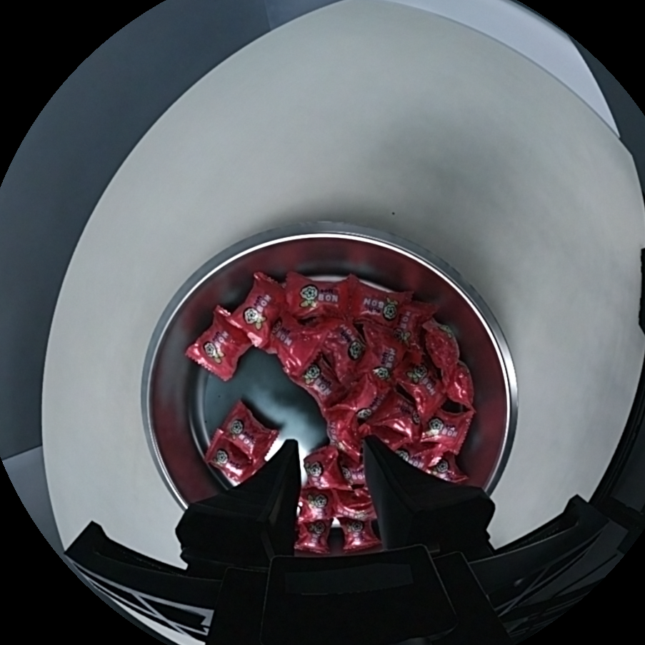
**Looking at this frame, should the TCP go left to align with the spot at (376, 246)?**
No.

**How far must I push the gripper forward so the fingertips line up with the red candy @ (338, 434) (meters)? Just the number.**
0.02

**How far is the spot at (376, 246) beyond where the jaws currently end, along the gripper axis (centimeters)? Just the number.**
2

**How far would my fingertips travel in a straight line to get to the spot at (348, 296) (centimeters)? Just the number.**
9

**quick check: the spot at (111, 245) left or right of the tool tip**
left

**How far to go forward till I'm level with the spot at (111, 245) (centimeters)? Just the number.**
8

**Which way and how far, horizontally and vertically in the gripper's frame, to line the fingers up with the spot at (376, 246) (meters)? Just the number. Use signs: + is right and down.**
[0.02, -0.10]

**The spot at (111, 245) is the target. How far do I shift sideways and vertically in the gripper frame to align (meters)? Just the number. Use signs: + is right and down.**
[-0.21, -0.13]

